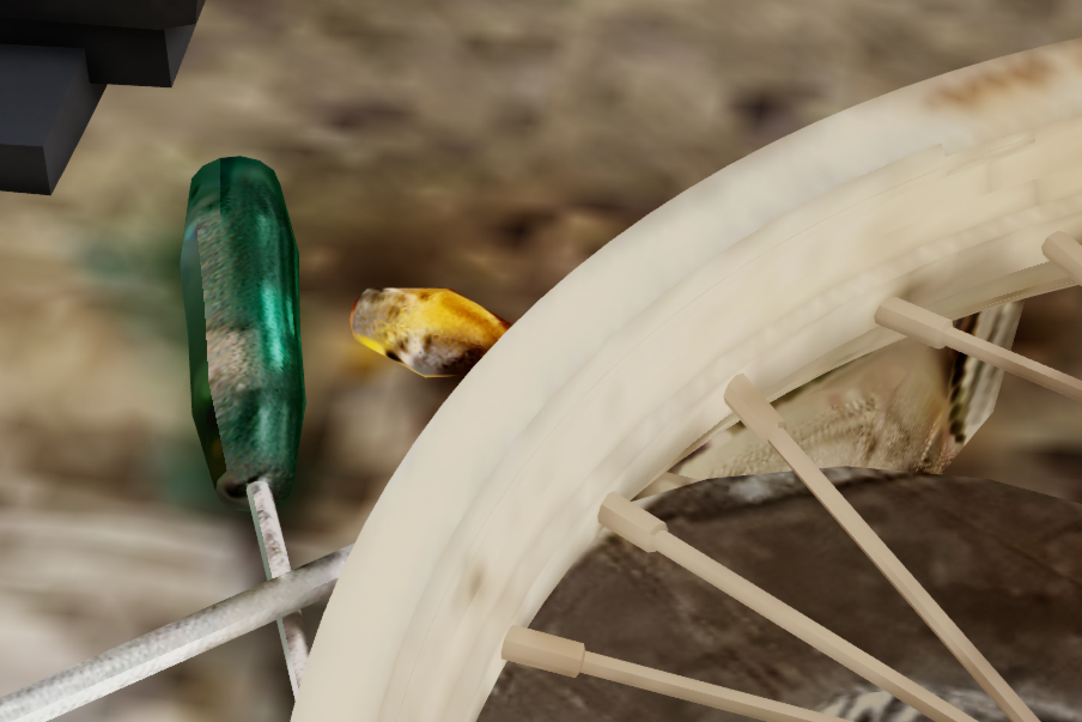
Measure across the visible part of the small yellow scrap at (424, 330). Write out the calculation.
Physical size ≈ 1.9 cm
Edge pixels: (405, 367), (446, 288)
Size in the image = √((446 − 405)² + (367 − 288)²) = 89 px
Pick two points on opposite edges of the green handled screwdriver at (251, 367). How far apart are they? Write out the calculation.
Physical size ≈ 2.4 cm
Edge pixels: (190, 371), (302, 365)
Size in the image = √((302 − 190)² + (371 − 365)²) = 112 px
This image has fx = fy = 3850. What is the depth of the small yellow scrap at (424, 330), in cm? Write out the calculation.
Depth = focal length × physical size ÷ size in the image = 3850 × 1.9 ÷ 89 = 82.2 cm
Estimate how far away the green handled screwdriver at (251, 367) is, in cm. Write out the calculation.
Depth = focal length × physical size ÷ size in the image = 3850 × 2.4 ÷ 112 = 82.5 cm
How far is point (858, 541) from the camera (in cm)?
63.8
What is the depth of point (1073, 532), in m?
0.690
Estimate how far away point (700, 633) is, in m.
0.663
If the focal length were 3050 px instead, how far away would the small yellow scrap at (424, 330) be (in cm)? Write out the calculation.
Depth = focal length × physical size ÷ size in the image = 3050 × 1.9 ÷ 89 = 65.1 cm
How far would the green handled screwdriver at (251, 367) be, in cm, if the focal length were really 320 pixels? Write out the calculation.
Depth = focal length × physical size ÷ size in the image = 320 × 2.4 ÷ 112 = 6.9 cm
